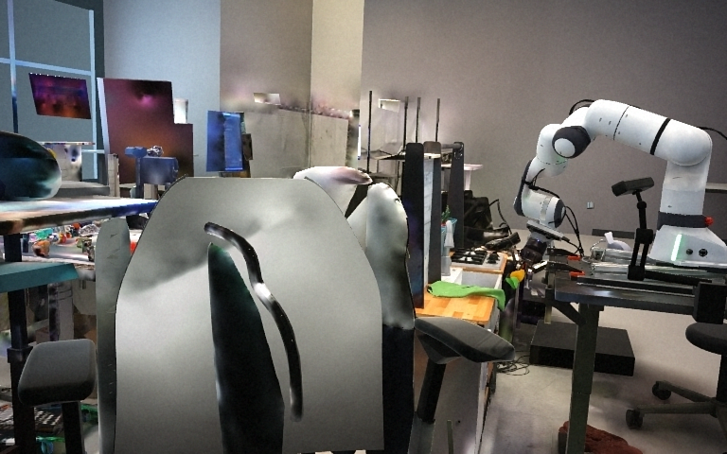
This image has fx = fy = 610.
1. depth check: the green towel near <444, 289> vs the surface at <617, 305>, which is farther
green towel near <444, 289>
2. From the camera's point of view, how much farther is the surface at <347, 421> than the surface at <221, 287>? (in meters) Number only.
0.34
3. Which one is farther, camera-wise: the surface at <280, 442> or the surface at <500, 416>?
surface at <500, 416>
4. What's the 3D distance the surface at <457, 181> to the green towel near <444, 289>? (in meters) Number only.
0.83
